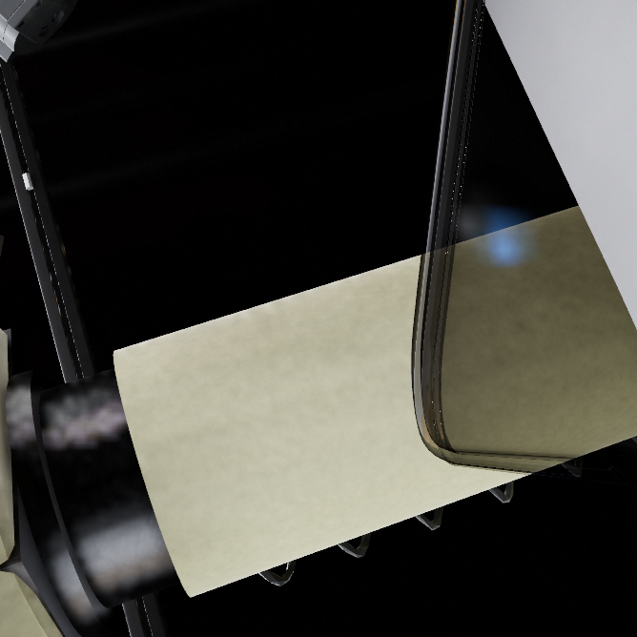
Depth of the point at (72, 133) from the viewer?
Approx. 1.60 meters.

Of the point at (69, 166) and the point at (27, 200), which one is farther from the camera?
The point at (69, 166).

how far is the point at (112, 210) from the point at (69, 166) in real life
Approx. 0.15 meters.

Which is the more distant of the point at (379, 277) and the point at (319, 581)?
The point at (319, 581).

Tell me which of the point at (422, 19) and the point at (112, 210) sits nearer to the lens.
The point at (112, 210).

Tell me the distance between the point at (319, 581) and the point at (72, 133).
Approx. 0.92 meters.

